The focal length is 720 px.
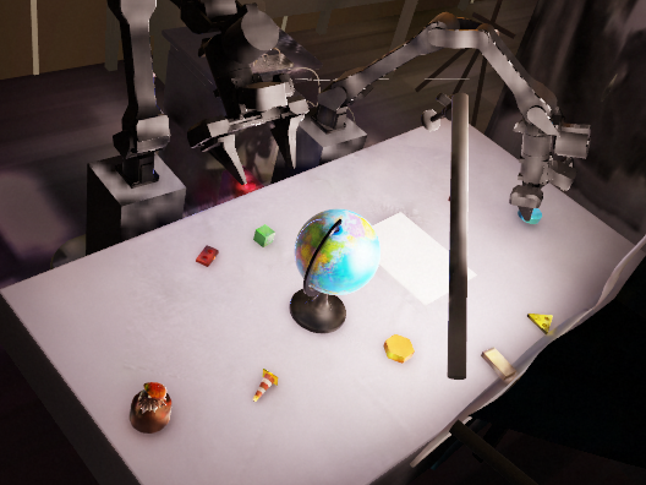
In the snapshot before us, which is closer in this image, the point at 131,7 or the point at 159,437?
the point at 159,437

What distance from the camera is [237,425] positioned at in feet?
3.480

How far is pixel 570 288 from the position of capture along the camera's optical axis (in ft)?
4.834

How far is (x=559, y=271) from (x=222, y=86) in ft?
2.757

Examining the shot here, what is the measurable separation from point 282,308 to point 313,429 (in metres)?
0.241

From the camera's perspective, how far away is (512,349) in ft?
4.288

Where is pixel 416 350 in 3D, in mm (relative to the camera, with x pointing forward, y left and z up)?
(1251, -162, -187)

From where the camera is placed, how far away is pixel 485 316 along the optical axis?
1.354 meters

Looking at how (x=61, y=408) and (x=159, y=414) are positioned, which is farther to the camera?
(x=61, y=408)

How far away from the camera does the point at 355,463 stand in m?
1.061

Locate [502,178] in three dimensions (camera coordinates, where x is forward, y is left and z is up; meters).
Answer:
(1.714, -0.424, 0.152)

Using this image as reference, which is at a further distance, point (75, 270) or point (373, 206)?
point (373, 206)

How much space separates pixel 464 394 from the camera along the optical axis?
3.950ft

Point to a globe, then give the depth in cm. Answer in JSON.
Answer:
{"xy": [333, 267], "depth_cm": 110.3}

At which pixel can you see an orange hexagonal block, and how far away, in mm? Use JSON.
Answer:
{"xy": [399, 344], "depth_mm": 1230}

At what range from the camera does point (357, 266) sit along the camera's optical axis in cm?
111.0

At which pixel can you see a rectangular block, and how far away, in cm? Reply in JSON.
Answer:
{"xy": [501, 369], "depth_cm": 124.9}

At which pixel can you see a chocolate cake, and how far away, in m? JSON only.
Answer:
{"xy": [149, 409], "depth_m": 0.977}

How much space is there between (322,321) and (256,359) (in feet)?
0.461

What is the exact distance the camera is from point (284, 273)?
4.307 feet

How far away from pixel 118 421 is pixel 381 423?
39.5cm
